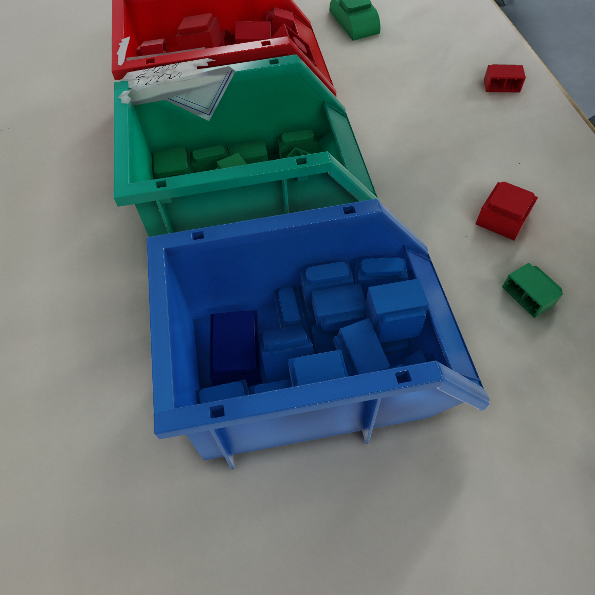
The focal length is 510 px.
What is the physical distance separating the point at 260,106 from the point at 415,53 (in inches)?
8.22

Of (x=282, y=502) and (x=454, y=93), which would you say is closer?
(x=282, y=502)

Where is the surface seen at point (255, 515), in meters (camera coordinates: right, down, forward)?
(-0.024, 0.123, 0.289)

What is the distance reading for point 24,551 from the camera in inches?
11.09

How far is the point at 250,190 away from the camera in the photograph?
1.123ft

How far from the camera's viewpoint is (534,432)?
31.0 centimetres

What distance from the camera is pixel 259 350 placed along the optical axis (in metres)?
0.325

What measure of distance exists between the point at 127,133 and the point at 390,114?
0.794 ft

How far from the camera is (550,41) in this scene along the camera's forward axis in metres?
1.825

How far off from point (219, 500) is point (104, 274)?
0.627ft

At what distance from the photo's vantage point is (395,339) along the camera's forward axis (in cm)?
31.3

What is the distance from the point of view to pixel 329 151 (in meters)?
0.432

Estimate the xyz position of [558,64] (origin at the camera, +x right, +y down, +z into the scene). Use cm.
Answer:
(87.2, -77.9, 175.5)

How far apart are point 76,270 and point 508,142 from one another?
37.0 cm

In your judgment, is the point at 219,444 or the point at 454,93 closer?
the point at 219,444

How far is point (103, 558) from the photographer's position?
0.279 m

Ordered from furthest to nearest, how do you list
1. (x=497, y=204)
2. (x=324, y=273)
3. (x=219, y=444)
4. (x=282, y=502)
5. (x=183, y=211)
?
(x=497, y=204), (x=183, y=211), (x=324, y=273), (x=282, y=502), (x=219, y=444)

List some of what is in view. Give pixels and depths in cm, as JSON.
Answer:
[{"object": "small green block", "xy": [540, 292], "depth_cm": 34.5}, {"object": "blue block", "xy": [328, 277], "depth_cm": 31.6}, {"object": "small red block", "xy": [498, 73], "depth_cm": 47.4}]
